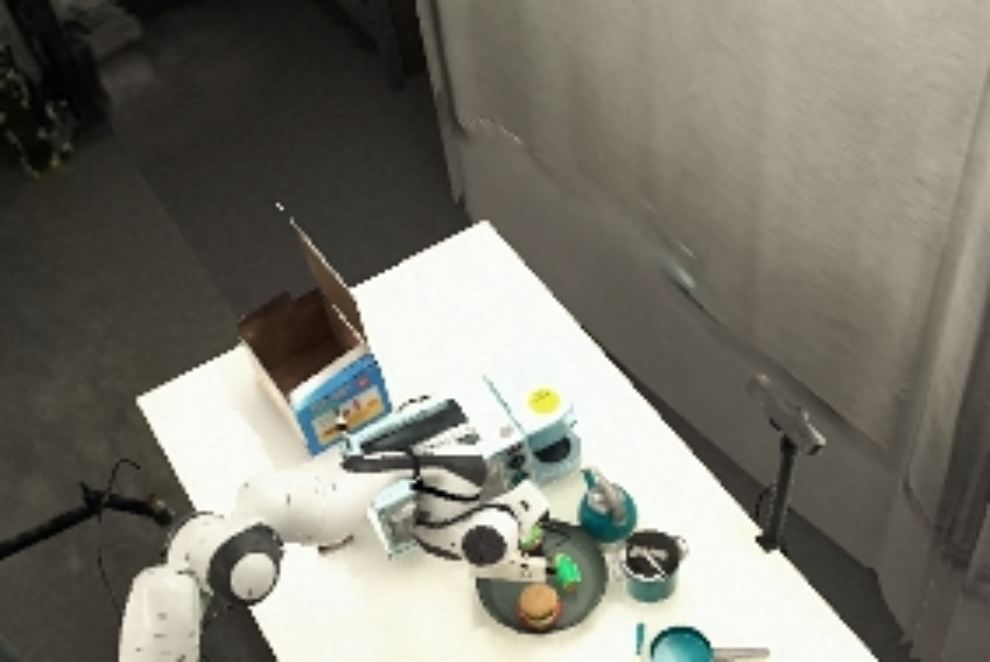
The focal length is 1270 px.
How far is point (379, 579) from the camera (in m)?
2.476
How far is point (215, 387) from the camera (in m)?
2.827
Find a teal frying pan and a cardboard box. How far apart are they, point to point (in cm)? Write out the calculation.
Teal frying pan: at (690, 649), depth ≈ 229.6 cm
Cardboard box: at (295, 331), depth ≈ 278.8 cm
Gap in the image plane ≈ 100.9 cm
Depth gap = 278.8 − 229.6 = 49.2 cm
Straight-line distance = √(gap in the image plane² + depth gap²) = √(100.9² + 49.2²) = 112.3 cm
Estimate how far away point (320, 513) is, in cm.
188.0
